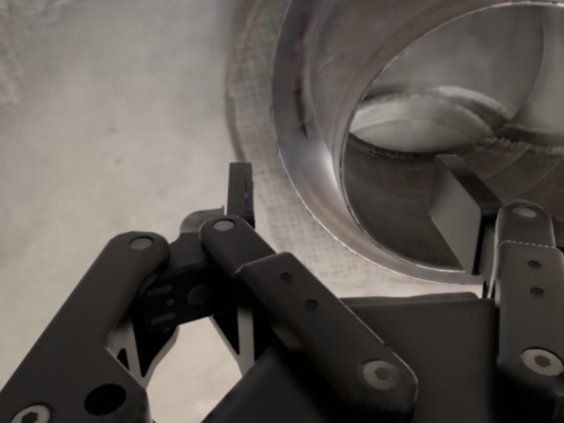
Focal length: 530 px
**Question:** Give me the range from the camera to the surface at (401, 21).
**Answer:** Its depth is about 19.3 cm.

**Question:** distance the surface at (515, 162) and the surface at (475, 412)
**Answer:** Close to 23.7 cm.

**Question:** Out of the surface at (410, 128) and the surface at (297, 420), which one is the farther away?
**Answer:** The surface at (410, 128) is further away.

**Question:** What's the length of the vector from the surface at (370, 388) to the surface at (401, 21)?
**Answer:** About 15.3 cm, straight-line.

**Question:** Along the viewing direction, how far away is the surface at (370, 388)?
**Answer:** The camera is 7.5 cm from the surface at (370, 388).

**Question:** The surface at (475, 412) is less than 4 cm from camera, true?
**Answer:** no

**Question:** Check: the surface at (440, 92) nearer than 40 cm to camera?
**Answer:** yes

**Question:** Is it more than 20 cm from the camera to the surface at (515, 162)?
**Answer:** yes

